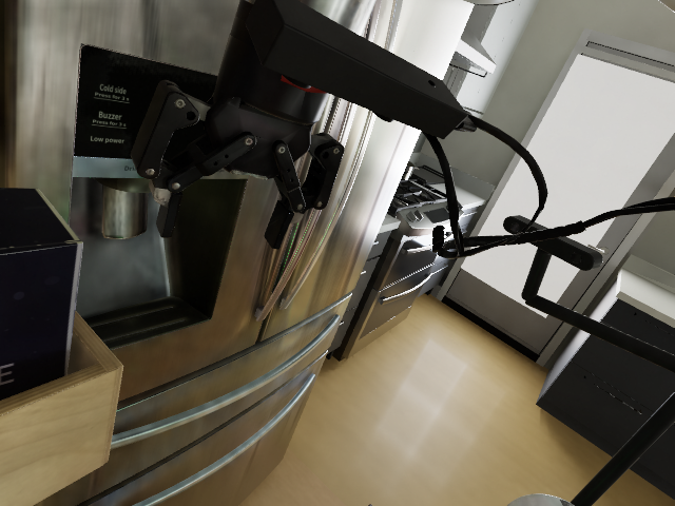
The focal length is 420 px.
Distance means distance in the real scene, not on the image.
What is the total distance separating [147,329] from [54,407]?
45.1cm

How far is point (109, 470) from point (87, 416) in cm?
62.7

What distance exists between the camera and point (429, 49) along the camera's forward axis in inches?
34.93

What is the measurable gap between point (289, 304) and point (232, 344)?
164 mm

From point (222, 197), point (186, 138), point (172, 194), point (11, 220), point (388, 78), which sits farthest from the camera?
point (222, 197)

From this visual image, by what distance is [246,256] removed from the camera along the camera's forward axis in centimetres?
74.4

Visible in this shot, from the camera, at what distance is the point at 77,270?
25.5 centimetres

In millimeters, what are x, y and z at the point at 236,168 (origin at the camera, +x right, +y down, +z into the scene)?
(-72, -61, 299)

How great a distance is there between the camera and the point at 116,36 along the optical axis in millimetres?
420

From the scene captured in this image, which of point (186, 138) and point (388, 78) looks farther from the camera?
point (186, 138)

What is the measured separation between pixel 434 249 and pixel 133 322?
56.6 centimetres

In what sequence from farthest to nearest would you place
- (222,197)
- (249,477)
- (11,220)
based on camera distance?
(249,477), (222,197), (11,220)

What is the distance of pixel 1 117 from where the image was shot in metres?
0.405

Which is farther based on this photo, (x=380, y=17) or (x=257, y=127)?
(x=380, y=17)

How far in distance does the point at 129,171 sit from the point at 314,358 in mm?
946

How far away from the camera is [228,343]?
0.845 m

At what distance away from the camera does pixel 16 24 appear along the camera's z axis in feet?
1.198

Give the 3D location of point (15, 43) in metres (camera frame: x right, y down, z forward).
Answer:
(-0.287, -0.187, 0.371)

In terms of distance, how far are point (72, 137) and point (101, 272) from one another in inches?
11.79

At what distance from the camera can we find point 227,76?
0.264 meters

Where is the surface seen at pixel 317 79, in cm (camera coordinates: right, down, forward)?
(-0.9, -8.3, 20.0)

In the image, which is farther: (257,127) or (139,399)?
(139,399)

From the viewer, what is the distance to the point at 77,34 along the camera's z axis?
39.7cm
